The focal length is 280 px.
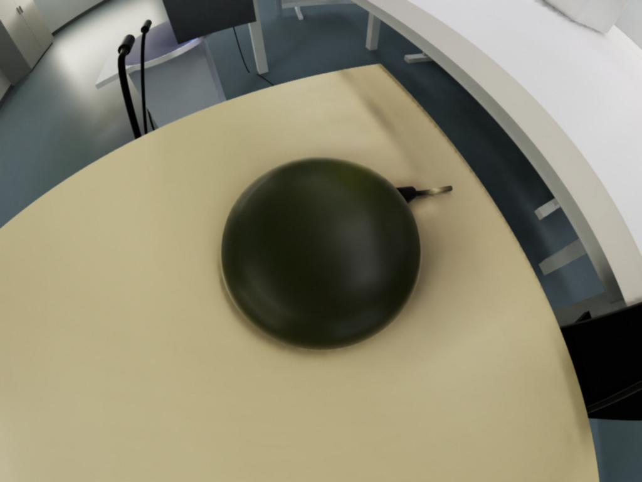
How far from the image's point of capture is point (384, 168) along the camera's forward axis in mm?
162

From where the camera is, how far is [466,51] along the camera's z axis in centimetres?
13.9

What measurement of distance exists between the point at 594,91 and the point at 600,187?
123 millimetres

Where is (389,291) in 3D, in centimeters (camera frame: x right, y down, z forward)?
(2.7, 2.0, 11.0)

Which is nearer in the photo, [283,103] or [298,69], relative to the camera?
[283,103]

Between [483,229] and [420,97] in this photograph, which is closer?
[483,229]

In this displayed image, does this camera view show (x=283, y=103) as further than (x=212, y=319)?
Yes

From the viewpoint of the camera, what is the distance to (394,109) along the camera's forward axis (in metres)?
0.18

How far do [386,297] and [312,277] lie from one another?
3.1cm

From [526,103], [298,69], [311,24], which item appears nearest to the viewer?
[526,103]

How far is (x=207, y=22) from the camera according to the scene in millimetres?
346

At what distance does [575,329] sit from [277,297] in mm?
179

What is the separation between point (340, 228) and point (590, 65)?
0.31 meters

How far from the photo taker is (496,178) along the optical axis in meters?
1.01

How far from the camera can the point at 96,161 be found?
0.570ft

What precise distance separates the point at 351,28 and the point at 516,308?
198.2 cm

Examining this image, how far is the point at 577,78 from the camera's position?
0.427 feet

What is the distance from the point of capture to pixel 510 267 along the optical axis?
13.6 cm

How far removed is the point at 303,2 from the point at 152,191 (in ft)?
7.04

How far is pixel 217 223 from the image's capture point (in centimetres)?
14.9

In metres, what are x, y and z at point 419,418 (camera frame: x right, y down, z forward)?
(0.046, 0.082, 0.108)

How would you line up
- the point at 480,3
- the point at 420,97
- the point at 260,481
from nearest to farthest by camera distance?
the point at 260,481, the point at 480,3, the point at 420,97

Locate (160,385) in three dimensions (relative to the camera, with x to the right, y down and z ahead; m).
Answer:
(-0.080, 0.072, 0.114)
